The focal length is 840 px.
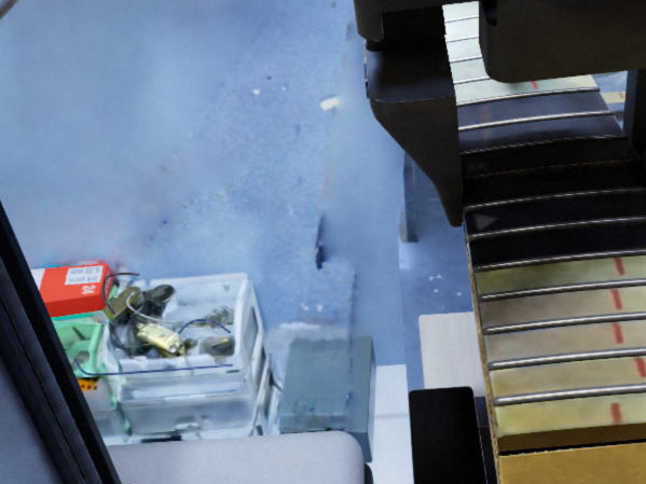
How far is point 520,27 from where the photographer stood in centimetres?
18.2

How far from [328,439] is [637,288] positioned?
40.89 inches

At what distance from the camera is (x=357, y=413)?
1376mm

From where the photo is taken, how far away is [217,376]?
1351mm

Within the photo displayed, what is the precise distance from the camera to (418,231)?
0.49 metres

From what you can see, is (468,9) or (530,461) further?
(468,9)

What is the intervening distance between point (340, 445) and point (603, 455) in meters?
1.05

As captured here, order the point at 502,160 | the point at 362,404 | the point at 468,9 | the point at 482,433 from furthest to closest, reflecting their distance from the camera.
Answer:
1. the point at 362,404
2. the point at 468,9
3. the point at 482,433
4. the point at 502,160

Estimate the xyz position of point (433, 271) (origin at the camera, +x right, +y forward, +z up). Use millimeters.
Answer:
(60, 457, -16)

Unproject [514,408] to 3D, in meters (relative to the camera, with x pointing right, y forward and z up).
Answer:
(0.040, 0.173, -0.034)

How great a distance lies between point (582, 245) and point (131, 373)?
1155 mm

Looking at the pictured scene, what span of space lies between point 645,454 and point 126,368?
4.078ft

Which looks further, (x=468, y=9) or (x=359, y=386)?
(x=359, y=386)

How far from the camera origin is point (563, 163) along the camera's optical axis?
249 millimetres

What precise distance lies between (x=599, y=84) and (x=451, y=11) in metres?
0.21

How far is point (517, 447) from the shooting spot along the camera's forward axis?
170 mm

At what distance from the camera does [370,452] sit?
1374 millimetres

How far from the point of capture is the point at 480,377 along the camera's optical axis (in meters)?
0.33

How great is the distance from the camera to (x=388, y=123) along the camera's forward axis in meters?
0.20

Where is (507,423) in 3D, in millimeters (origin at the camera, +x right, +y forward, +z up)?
(37, 170, -37)

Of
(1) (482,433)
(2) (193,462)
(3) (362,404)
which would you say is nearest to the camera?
(1) (482,433)

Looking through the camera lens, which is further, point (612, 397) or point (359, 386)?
point (359, 386)

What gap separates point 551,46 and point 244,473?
1.06m
